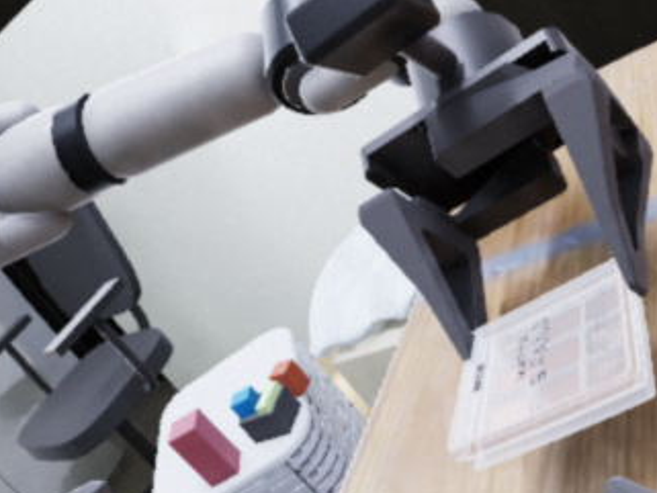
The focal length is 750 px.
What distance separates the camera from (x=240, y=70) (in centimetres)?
41.2

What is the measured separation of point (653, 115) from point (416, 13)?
9.62 inches

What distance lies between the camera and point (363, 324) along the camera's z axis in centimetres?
124.8

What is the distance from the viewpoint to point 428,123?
0.972 ft

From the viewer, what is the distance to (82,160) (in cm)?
44.1

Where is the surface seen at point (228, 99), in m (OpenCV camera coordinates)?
(-0.058, -0.084, 0.419)

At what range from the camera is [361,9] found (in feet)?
0.78

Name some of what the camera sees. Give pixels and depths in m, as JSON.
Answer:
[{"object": "eyeshadow palette", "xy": [582, 332], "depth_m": 0.238}]

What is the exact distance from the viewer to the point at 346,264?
1.38m

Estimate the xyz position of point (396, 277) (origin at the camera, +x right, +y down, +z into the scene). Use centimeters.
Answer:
(11.1, 5.1, 123.6)

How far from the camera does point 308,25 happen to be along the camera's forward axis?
24.8cm

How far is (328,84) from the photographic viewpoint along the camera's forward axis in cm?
39.0

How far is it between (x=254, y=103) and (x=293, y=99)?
2.4 centimetres
